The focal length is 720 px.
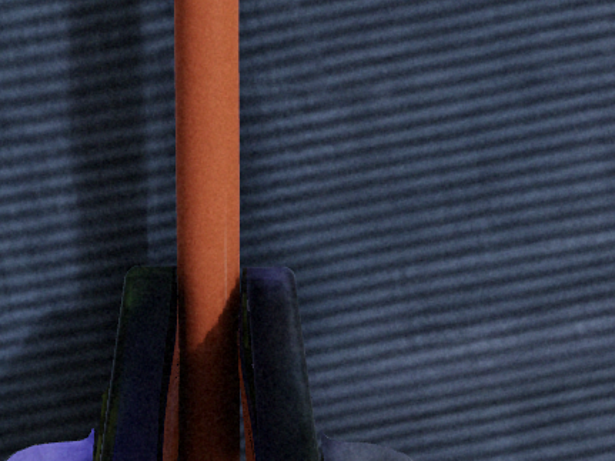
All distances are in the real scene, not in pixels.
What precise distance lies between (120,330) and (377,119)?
53mm

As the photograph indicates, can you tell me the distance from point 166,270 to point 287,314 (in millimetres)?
17

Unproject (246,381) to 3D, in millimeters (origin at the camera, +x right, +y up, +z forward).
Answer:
(-7, -17, 81)

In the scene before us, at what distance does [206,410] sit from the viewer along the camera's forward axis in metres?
0.094

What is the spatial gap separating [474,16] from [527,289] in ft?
0.145

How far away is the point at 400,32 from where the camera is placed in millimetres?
113

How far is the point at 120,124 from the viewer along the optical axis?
4.30 inches

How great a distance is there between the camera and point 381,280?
0.386ft

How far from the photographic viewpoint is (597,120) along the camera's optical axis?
119 millimetres

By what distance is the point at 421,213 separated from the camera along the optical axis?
11.7cm

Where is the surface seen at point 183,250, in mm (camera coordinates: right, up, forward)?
(-16, -3, 92)

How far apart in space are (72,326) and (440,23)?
0.075m

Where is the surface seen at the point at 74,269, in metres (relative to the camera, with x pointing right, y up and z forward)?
(-0.037, -0.006, 0.111)

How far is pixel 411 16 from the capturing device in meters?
0.113

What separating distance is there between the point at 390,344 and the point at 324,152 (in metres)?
0.033

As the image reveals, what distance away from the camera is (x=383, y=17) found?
0.113 meters

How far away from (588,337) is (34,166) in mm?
93

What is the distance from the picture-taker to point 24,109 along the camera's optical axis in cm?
10.7
